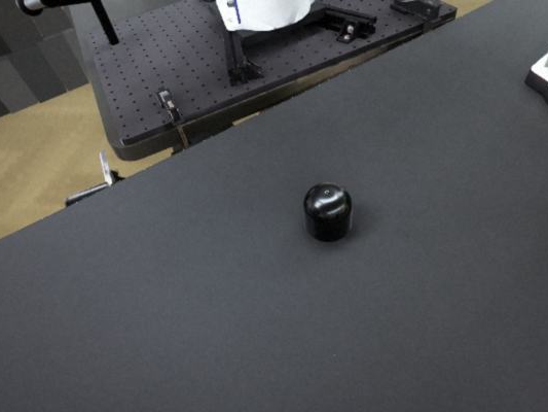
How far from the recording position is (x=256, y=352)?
1.096 ft

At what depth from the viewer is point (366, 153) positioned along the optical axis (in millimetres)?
481

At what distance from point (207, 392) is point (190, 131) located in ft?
1.34

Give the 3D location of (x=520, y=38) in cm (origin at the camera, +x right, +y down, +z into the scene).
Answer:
(39.9, -27.1, 60.4)

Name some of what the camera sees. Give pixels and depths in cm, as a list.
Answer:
- black lid (324, 203): 37.1 cm

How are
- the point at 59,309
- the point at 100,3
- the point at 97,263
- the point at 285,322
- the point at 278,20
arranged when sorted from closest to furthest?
the point at 285,322, the point at 59,309, the point at 97,263, the point at 278,20, the point at 100,3

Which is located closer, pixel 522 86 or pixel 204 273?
pixel 204 273

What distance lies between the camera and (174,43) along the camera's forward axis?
29.22 inches

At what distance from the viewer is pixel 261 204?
0.45m

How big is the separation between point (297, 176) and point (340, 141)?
0.09m

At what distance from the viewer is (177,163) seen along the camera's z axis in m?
0.52

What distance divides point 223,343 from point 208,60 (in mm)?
535

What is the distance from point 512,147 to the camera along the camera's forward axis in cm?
45.7

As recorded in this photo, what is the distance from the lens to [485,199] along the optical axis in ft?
1.36

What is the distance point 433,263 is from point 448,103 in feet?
0.88

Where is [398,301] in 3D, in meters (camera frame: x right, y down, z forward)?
(0.118, 0.091, 0.351)

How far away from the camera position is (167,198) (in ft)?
1.55

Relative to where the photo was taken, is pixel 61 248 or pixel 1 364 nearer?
pixel 1 364
